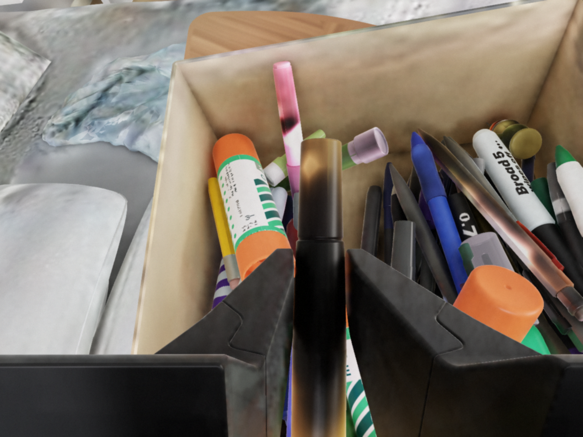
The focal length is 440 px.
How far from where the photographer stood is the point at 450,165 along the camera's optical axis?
230mm

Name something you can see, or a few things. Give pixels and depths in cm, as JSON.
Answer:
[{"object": "glue stick", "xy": [239, 160], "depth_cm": 24.2}]

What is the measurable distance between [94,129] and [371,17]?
0.71m

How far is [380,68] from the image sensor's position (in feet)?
0.78

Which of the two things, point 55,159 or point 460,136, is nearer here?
point 460,136

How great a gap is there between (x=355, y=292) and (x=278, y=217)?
0.411ft

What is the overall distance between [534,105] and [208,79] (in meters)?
0.19

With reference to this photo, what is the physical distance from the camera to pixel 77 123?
110.0 cm

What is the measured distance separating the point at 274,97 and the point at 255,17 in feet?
0.61

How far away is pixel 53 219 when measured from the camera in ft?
2.23

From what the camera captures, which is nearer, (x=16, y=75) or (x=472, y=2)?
(x=472, y=2)

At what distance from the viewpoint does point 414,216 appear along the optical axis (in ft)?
0.76

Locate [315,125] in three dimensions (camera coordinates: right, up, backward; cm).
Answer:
(1.5, 5.7, -27.4)

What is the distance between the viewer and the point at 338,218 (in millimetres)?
103

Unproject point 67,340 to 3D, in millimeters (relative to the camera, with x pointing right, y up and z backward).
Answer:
(-297, -162, -590)

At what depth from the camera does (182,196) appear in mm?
219

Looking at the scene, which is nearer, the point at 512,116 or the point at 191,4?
the point at 512,116

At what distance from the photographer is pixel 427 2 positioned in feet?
3.46
